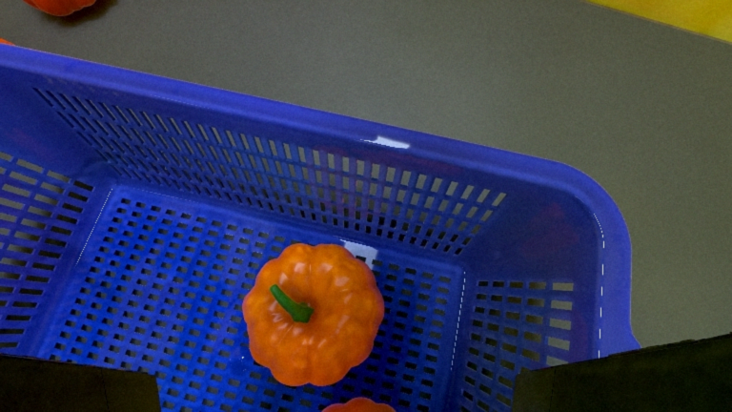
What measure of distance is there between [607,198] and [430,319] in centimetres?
12.4

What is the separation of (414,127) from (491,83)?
0.246ft

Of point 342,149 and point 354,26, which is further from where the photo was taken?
point 354,26

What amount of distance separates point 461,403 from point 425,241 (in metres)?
0.100

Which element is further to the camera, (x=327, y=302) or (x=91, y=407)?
(x=327, y=302)

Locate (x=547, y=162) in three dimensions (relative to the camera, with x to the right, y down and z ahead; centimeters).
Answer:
(7.9, -1.9, 14.4)

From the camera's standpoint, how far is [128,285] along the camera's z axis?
22.5 centimetres

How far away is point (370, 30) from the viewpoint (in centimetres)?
28.5

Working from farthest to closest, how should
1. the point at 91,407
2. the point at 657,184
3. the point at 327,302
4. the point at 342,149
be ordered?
the point at 657,184 > the point at 327,302 > the point at 342,149 > the point at 91,407

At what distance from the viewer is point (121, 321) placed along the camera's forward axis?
21.8 centimetres

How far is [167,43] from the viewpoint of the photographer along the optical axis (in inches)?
11.22

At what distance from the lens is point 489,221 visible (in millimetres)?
175

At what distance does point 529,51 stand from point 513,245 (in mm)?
188

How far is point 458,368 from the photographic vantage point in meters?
0.205

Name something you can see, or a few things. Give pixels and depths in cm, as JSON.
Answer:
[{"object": "orange pumpkin", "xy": [317, 288], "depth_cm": 18.4}, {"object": "blue plastic basket", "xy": [584, 249], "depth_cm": 14.1}]

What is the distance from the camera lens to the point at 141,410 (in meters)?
0.075

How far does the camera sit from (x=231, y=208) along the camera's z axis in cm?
23.7

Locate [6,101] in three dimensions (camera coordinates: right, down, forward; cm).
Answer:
(-19.4, -5.6, 17.9)
